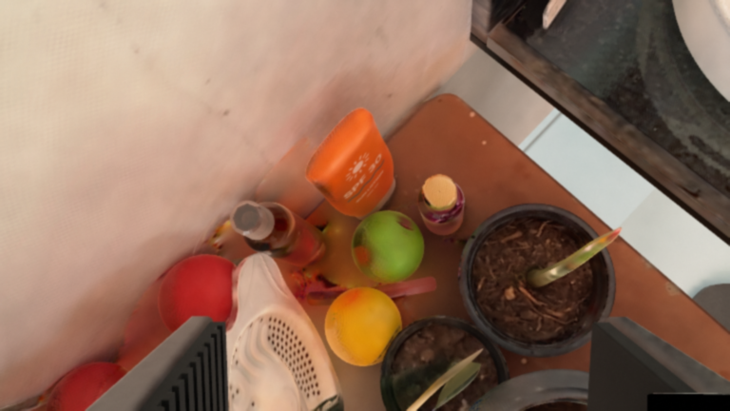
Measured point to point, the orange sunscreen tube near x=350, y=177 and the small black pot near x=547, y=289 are 0.202 meters apart.
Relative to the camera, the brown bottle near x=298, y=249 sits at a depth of 0.485 meters.
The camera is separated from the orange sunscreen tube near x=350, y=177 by 0.430 meters.
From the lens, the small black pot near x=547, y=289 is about 0.480 meters away.
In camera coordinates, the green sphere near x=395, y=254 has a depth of 0.491 meters.
